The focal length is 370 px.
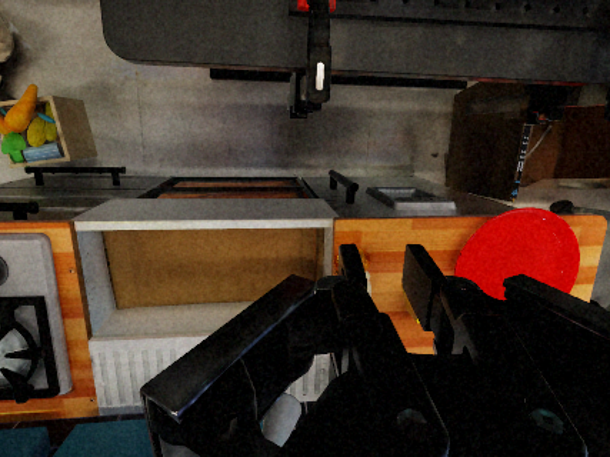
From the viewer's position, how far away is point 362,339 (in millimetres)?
90

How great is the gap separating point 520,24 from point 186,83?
81.4cm

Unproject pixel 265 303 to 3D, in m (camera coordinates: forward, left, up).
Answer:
(0.105, 0.011, -0.022)

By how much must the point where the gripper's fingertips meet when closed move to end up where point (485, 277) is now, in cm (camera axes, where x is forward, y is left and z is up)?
(34.9, -22.0, -5.4)

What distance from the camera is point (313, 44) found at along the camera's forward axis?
252mm

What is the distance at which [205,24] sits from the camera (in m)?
0.280

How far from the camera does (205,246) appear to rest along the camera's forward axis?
21.72 inches

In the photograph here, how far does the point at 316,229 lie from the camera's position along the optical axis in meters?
0.559

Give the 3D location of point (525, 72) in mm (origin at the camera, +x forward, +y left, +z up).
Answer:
(318, -190, 135)

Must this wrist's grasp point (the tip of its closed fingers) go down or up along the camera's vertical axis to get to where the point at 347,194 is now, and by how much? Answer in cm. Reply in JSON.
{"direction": "up", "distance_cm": 7.4}

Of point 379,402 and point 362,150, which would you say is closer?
point 379,402

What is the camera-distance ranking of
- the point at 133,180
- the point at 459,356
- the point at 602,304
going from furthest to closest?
the point at 602,304, the point at 133,180, the point at 459,356

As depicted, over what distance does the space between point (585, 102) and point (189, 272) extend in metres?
0.525

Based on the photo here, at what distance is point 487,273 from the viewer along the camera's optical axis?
0.517 metres

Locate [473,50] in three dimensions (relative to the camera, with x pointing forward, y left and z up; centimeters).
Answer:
(30.9, -14.2, 14.9)

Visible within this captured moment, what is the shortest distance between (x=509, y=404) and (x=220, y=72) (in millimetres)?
956

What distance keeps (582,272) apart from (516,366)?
0.582m

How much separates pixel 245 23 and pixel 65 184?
28.38 inches

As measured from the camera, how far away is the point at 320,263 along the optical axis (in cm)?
57.8

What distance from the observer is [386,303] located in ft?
1.691

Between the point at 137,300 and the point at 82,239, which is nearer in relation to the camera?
the point at 82,239

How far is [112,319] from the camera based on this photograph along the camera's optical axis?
1.765 feet

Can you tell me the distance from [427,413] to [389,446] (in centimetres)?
1.0

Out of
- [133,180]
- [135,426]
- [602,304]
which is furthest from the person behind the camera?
[602,304]

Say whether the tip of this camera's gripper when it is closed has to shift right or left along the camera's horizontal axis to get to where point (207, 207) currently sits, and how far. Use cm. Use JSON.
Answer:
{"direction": "left", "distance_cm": 17.8}

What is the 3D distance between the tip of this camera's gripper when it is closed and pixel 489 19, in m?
0.246
